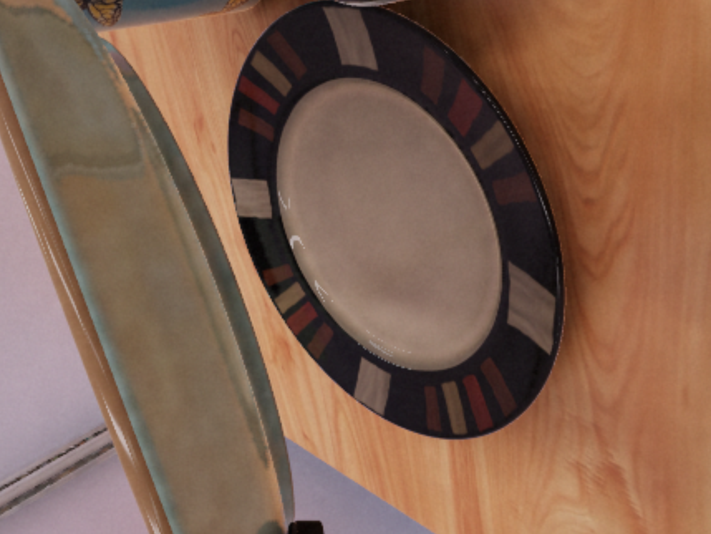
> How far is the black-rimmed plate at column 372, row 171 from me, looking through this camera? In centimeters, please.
28.2cm
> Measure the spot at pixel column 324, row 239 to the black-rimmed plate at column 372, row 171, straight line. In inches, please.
2.7in
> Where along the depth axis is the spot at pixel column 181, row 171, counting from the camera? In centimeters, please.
9.3cm
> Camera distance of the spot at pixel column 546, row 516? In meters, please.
0.301m
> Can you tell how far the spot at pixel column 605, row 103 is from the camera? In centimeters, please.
19.4cm
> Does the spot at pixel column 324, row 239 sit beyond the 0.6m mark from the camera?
no
